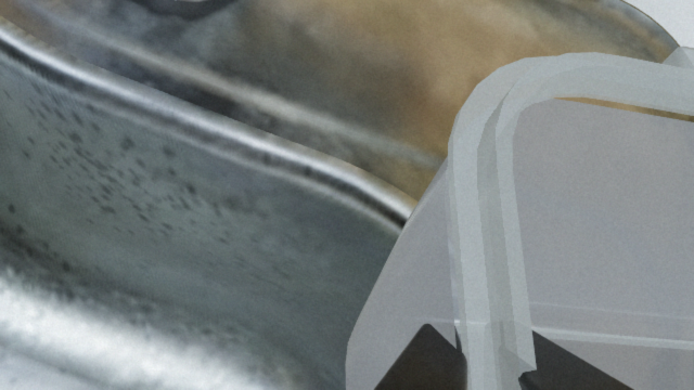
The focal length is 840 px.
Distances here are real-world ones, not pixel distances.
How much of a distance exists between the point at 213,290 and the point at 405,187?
0.460ft

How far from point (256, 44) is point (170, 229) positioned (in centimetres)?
8.9

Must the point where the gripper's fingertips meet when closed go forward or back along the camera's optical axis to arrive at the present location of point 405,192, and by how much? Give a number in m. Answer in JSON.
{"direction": "forward", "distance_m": 0.147}

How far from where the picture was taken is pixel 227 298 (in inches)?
14.47

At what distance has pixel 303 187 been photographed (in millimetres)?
257

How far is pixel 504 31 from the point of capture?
0.289 metres

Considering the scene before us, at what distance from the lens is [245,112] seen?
253 mm

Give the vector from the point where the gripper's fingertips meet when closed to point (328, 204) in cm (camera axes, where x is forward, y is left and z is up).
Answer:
(15.3, 2.1, 1.9)

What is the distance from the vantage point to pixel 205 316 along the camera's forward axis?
0.380 meters

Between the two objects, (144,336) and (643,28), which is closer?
(643,28)

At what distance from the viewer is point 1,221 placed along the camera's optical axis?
37.2cm

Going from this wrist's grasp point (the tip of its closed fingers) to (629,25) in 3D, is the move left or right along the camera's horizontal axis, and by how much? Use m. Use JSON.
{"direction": "right", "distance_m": 0.088}

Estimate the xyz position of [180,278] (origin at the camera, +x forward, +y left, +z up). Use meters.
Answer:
(0.363, 0.072, -0.037)

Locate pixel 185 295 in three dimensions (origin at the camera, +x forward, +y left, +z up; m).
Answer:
(0.373, 0.072, -0.045)

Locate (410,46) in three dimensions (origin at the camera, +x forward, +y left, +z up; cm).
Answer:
(27.7, -2.1, 4.9)

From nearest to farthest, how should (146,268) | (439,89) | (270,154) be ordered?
(270,154), (439,89), (146,268)

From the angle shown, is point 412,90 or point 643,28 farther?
point 643,28

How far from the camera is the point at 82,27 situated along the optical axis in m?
0.248

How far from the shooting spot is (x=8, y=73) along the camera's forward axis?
256 mm

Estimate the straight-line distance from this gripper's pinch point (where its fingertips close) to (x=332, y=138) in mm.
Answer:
156

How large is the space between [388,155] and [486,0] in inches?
2.93

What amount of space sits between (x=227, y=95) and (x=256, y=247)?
68 millimetres

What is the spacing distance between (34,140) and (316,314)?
0.128m

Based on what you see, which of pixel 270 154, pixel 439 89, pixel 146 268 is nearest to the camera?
pixel 270 154

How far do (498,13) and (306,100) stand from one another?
0.081 metres

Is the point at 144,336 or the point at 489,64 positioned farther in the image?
the point at 144,336

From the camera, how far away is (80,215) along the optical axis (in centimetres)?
33.7
